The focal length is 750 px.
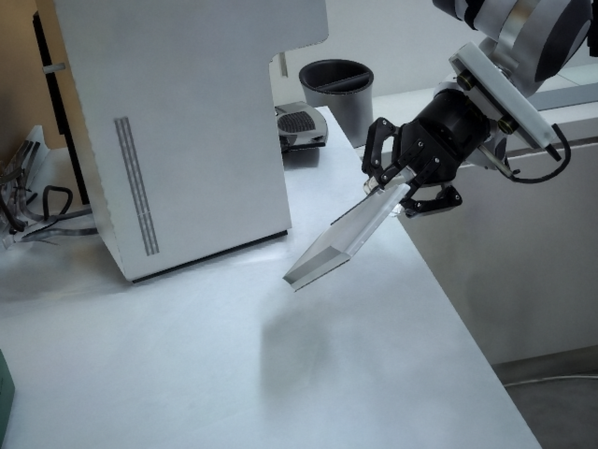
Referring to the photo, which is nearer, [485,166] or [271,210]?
[485,166]

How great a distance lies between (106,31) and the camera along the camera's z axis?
0.835m

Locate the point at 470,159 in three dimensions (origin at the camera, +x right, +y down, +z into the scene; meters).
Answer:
(0.208, -0.079, 0.905)

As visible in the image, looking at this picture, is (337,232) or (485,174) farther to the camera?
(485,174)

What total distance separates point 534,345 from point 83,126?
142.7 cm

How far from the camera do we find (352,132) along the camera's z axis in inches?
66.69

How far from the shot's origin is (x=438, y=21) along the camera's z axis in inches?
79.08

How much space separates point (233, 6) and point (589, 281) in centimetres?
133.5

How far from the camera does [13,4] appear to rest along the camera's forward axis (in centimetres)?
159.0

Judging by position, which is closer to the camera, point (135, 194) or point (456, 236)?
point (135, 194)

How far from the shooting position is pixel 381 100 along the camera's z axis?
2033 mm

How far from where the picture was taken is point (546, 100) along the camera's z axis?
6.032ft

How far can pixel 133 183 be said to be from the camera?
90.6cm

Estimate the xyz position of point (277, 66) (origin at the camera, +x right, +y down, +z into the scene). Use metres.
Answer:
(-0.056, -0.422, 2.002)

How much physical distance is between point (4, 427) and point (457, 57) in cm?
57.4

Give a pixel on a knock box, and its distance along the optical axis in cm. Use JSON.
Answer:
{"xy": [345, 79], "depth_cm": 177.9}

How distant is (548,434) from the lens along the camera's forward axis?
182.9cm

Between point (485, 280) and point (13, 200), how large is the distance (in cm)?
113.6
